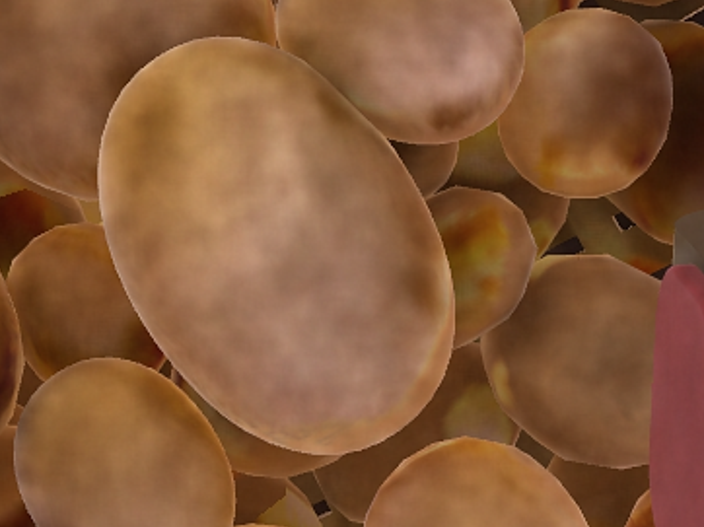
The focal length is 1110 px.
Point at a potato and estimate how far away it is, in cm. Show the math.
Position in the image: (333, 333)
Edges: (156, 56), (392, 434)
Span in pixels = √((392 − 156)² + (434 − 56)²) = 446 px
Actual span ≈ 7.7 cm
Distance from the camera = focal length × actual span ÷ span in pixels = 1110 × 7.7 ÷ 446 = 19.2 cm
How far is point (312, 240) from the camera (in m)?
0.18
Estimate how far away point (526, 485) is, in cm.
21.1
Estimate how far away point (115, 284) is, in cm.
23.2
